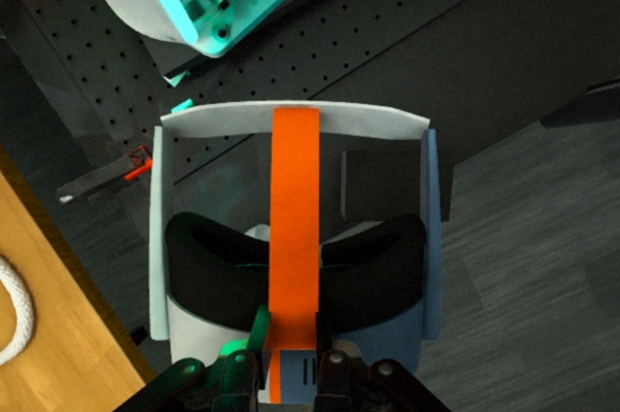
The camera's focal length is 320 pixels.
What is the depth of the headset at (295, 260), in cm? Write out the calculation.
Physical size: about 16.9 cm
Opposite edges: (295, 100), (295, 403)
Size in pixels = 403 - 100 = 303 px
Distance = focal length * physical size / size in pixels = 320 * 16.9 / 303 = 17.8 cm
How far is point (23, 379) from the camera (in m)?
0.44
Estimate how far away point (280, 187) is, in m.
0.17
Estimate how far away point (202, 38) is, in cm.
30.1
